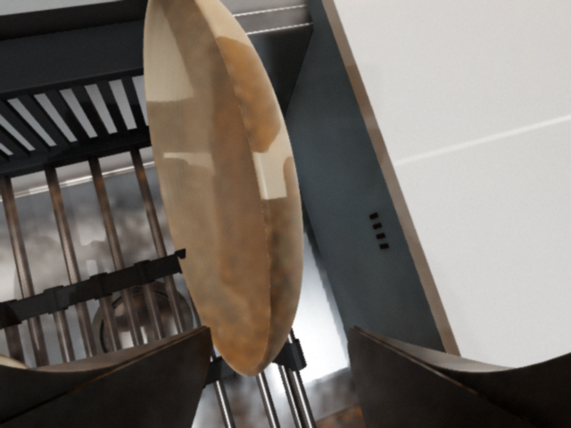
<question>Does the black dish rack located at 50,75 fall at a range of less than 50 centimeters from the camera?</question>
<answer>Yes</answer>
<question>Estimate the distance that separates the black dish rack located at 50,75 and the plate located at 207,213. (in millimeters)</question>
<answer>Approx. 134 millimeters</answer>
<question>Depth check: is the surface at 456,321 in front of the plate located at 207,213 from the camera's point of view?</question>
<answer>Yes</answer>
